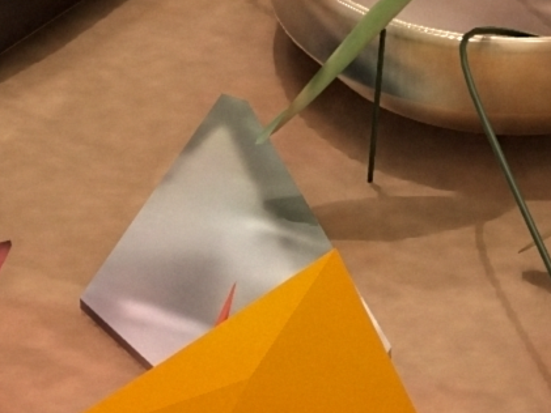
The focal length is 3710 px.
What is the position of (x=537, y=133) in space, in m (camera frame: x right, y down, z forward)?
(0.041, -0.011, 0.588)

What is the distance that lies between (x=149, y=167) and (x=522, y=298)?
2.66 inches

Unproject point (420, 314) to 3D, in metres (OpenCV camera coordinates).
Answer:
(0.021, 0.016, 0.549)

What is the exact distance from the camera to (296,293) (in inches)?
18.29

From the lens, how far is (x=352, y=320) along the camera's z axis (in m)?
0.46

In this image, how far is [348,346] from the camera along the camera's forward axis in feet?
1.51

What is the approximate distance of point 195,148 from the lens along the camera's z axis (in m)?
0.58

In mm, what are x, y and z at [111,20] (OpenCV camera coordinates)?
(-27, -31, 620)

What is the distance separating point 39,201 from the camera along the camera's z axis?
575 mm

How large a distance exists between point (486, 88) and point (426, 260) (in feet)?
0.10

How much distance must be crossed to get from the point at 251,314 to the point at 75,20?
0.16m

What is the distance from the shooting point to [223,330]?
467 mm

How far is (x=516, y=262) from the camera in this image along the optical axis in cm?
56.0

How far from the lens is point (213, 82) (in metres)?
0.60

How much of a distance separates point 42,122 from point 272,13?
5.0cm

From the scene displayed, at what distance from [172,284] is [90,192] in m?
0.03

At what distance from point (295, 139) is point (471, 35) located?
0.04 meters

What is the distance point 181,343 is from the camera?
541 millimetres
